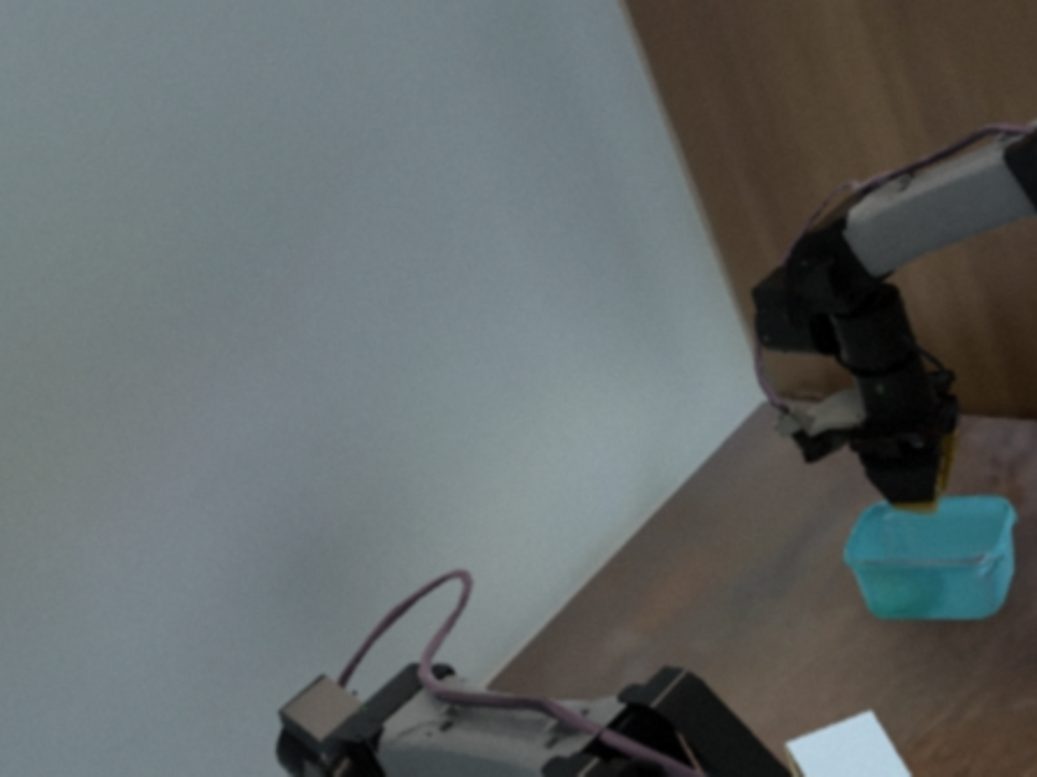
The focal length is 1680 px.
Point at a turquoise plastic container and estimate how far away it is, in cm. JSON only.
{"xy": [896, 550], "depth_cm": 151.5}
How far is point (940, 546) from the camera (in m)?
1.491
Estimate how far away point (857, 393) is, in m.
1.431
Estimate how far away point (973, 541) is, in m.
1.471
